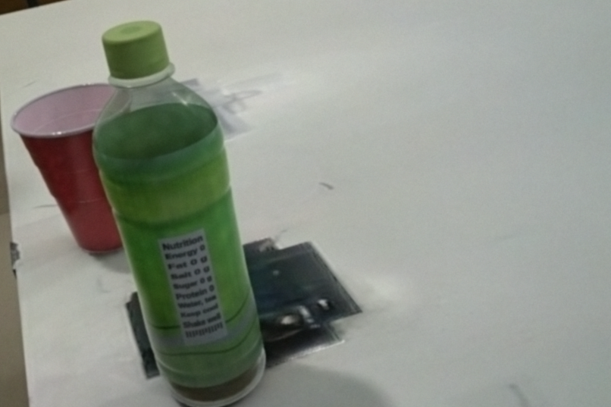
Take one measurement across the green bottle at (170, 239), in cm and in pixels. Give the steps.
Actual size ≈ 6.1 cm
Endpoints: (125, 249), (237, 225)
Size in pixels = √((237 - 125)² + (249 - 225)²) = 115 px
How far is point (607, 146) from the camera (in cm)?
66.4
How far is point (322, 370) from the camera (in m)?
0.49
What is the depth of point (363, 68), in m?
0.87
